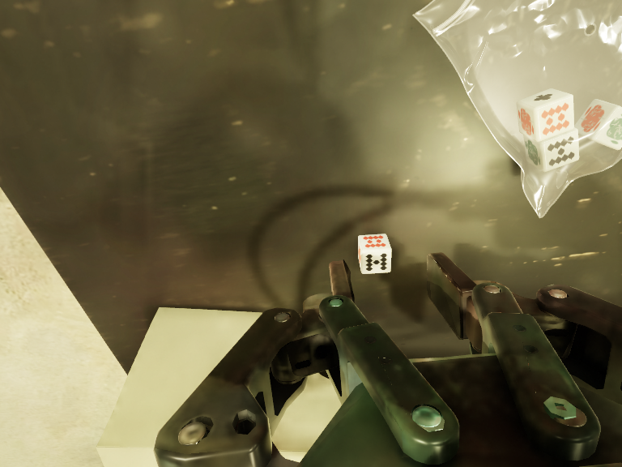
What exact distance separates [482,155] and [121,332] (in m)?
0.24

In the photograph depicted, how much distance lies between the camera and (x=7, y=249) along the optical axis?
2.181 ft

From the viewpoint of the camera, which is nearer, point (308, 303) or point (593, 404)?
point (593, 404)

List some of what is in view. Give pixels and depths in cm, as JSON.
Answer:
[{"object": "white die", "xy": [372, 244], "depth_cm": 19.5}]

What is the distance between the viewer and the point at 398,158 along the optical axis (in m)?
0.18

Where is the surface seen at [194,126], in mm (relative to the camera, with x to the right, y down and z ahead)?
(-54, -49, 173)

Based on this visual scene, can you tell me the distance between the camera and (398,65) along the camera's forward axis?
6.32 inches

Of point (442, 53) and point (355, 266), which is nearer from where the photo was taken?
point (442, 53)

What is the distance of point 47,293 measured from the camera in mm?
722

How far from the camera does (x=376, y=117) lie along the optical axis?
0.564 feet

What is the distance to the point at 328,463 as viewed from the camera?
7.1 cm

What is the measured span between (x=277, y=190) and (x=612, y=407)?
150mm

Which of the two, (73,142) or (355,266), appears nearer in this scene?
(73,142)

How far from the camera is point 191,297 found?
0.23 metres

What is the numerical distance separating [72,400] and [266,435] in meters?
1.06

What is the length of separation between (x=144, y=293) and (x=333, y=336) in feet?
0.52

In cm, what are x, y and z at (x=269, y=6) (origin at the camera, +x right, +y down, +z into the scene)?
(-1.7, -9.0, 14.8)

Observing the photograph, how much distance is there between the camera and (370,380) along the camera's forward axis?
0.275 feet
